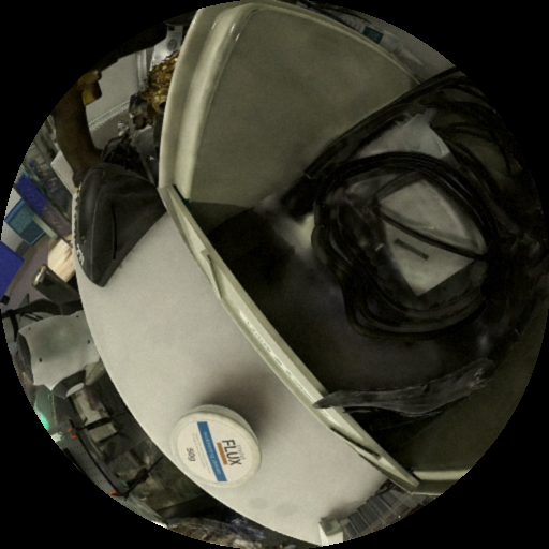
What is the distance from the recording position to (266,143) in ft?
0.248

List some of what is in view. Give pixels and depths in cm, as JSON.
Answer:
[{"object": "white cylinder", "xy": [232, 460], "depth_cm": 7.5}]

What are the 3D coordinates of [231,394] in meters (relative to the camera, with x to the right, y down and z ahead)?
(-0.032, 0.089, 0.120)

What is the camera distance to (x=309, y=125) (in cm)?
7.9

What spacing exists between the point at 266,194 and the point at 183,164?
0.057 m

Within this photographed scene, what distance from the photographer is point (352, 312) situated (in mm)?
79

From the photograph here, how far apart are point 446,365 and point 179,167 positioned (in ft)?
0.529

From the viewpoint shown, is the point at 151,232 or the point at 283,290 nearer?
the point at 283,290

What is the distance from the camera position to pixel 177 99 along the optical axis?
4.4 centimetres

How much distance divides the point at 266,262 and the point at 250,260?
0.034ft

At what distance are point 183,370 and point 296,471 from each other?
12.7 cm

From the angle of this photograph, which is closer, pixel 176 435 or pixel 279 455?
pixel 176 435

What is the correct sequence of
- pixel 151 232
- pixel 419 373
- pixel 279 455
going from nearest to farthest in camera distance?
pixel 419 373, pixel 279 455, pixel 151 232

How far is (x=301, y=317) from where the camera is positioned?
0.301 ft

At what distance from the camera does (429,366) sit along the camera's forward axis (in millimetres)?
66

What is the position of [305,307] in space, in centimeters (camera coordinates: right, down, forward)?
(1.5, 1.6, 9.4)

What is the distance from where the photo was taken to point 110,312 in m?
0.127

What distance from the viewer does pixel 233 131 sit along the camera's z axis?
0.060m
